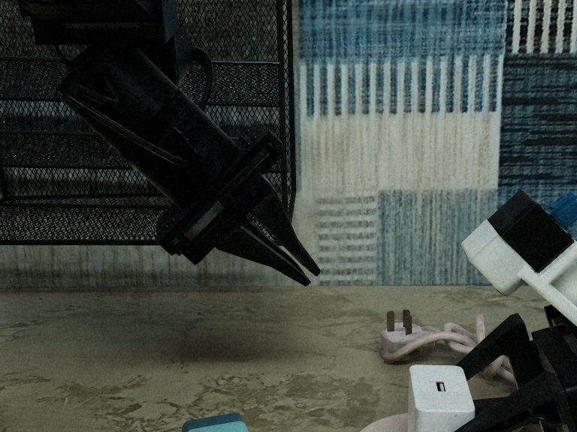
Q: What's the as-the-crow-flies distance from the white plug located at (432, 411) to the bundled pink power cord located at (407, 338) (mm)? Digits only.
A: 235
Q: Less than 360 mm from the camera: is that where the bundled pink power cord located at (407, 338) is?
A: no
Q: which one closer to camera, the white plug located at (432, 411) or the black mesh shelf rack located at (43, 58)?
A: white plug
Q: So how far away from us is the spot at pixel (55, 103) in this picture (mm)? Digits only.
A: 789
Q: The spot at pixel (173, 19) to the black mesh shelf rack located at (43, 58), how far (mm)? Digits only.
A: 242
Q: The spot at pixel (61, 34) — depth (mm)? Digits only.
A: 449
